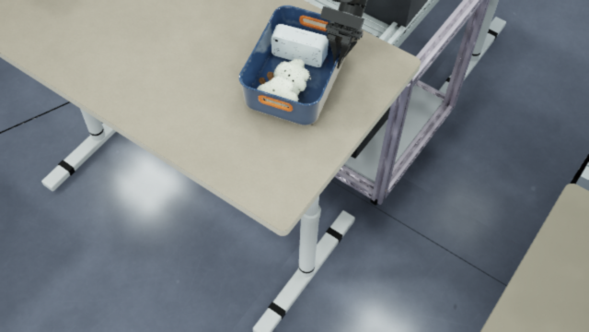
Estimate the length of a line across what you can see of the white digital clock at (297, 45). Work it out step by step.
Actual size ≈ 14.1 cm
Opposite edges: (271, 38), (327, 53)
Apparent size = sqrt((327 - 271)^2 + (53 - 38)^2) = 58 px
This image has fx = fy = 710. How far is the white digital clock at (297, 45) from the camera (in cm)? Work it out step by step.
Distance from the camera = focal length * actual size / apparent size = 710 * 14.1 / 58 = 172.6 cm
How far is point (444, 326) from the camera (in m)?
2.349
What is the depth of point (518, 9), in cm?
316.1
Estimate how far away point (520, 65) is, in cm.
298.3
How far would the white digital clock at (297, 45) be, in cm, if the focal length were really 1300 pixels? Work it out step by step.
Distance from the camera = focal length * actual size / apparent size = 1300 * 14.1 / 58 = 316.0 cm
